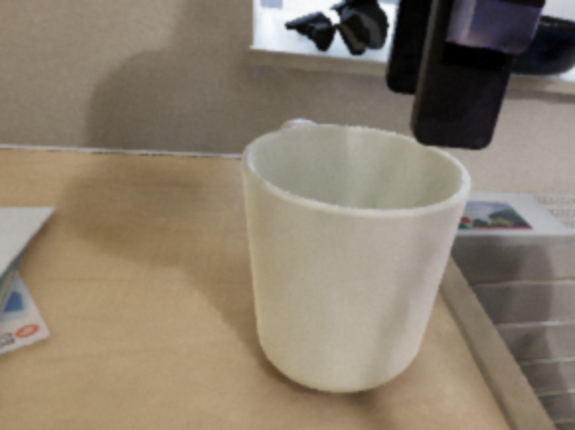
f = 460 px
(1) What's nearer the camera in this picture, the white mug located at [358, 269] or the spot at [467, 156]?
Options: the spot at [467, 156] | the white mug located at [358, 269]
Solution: the white mug located at [358, 269]
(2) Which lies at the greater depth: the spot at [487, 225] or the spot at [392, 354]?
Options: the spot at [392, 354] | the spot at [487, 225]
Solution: the spot at [487, 225]
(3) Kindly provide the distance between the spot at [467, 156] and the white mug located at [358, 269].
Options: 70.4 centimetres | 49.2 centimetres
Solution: 49.2 centimetres
